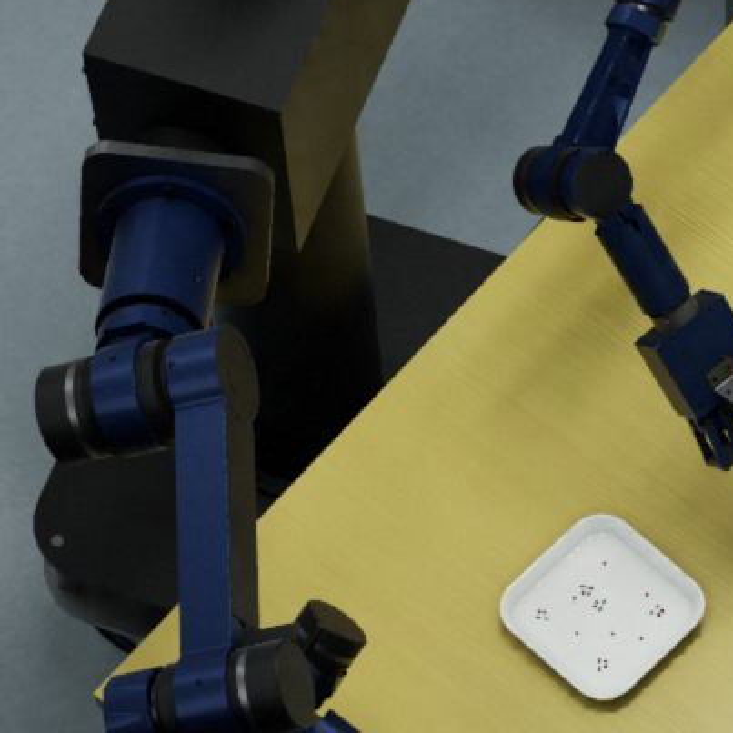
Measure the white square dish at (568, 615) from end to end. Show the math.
Physical span ≈ 14.8 cm
Edge pixels: (546, 661), (658, 550)
Span in the image = √((658 − 546)² + (661 − 550)²) = 158 px
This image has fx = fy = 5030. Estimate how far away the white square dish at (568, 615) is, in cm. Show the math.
Distance = focal length × physical span ÷ span in the image = 5030 × 14.8 ÷ 158 = 471.2 cm
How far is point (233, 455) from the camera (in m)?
4.08
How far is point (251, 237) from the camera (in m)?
4.30
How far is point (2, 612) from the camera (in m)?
5.39
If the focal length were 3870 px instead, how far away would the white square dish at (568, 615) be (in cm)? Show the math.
Distance = focal length × physical span ÷ span in the image = 3870 × 14.8 ÷ 158 = 362.5 cm
